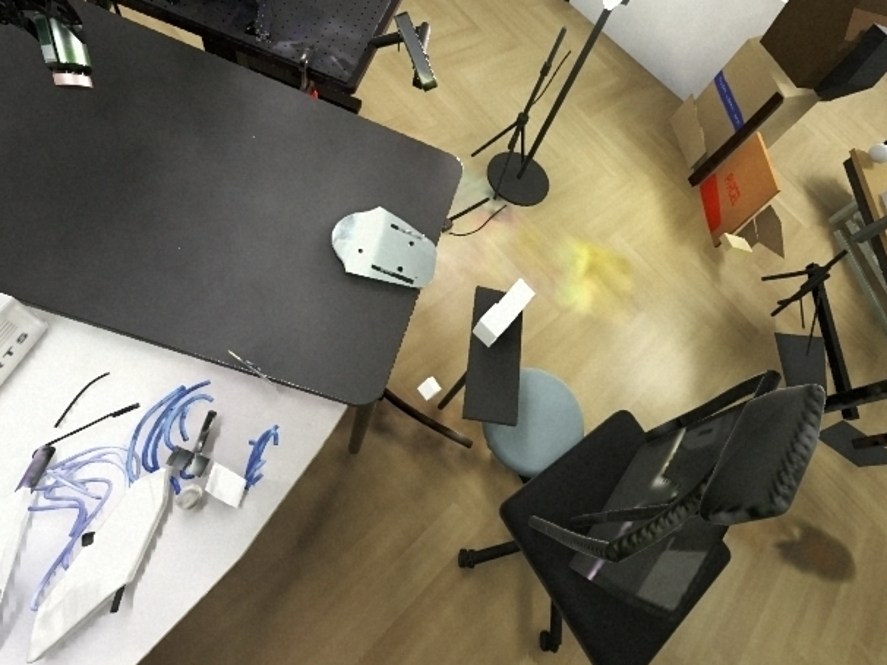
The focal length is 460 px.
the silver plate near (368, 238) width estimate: 22 centimetres.
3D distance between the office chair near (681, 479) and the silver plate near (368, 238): 85 centimetres.
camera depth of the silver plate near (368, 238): 100 centimetres.
